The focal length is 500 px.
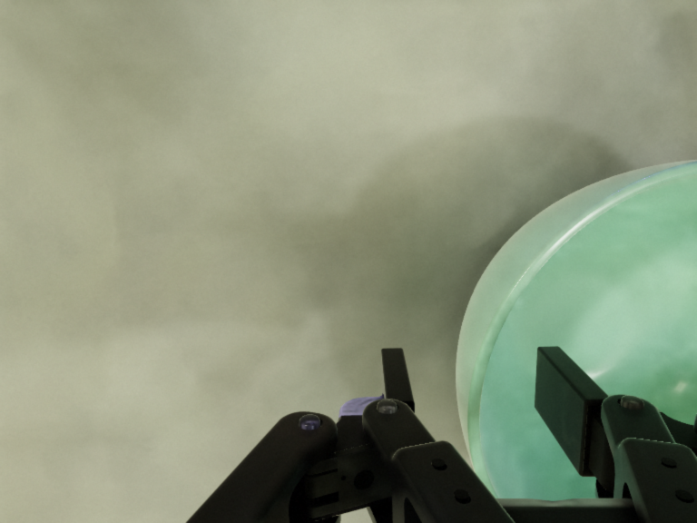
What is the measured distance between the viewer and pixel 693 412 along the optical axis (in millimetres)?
219

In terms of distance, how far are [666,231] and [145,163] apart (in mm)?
212

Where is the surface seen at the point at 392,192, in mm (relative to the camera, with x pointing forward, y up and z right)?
(207, 28, 18)

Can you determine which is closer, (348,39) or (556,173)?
(348,39)

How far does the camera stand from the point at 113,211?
197mm

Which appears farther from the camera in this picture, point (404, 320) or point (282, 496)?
point (404, 320)

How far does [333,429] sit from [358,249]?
0.352 ft

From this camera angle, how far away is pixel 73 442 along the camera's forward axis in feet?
0.720

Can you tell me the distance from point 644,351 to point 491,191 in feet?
0.347

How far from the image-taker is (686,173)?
14.1 centimetres

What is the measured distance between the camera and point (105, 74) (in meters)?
0.185

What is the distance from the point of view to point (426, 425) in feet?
0.775

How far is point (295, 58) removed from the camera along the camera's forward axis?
0.190m

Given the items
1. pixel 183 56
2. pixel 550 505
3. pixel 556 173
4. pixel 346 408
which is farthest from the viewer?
pixel 556 173

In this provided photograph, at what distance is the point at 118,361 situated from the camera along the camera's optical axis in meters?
0.213

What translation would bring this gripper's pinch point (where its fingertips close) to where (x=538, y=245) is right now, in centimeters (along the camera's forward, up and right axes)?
(-2.1, 4.2, 1.5)

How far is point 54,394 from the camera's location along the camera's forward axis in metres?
0.213

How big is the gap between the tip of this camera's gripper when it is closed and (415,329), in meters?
0.058

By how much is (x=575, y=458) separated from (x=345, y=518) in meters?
0.147

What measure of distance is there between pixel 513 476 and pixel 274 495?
0.135 meters

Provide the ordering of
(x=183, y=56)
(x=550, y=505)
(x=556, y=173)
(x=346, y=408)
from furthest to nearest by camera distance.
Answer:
(x=556, y=173) → (x=183, y=56) → (x=346, y=408) → (x=550, y=505)

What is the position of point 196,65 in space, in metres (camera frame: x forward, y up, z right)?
(0.187, 0.073, -0.057)

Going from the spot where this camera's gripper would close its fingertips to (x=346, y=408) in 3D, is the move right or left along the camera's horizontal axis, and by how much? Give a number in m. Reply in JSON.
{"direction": "left", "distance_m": 0.041}

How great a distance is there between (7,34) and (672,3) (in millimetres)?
252

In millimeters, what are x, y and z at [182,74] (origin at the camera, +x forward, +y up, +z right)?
(187, 70, -62)

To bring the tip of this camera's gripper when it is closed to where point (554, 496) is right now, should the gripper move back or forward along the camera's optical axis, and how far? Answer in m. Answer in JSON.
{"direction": "forward", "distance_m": 0.034}
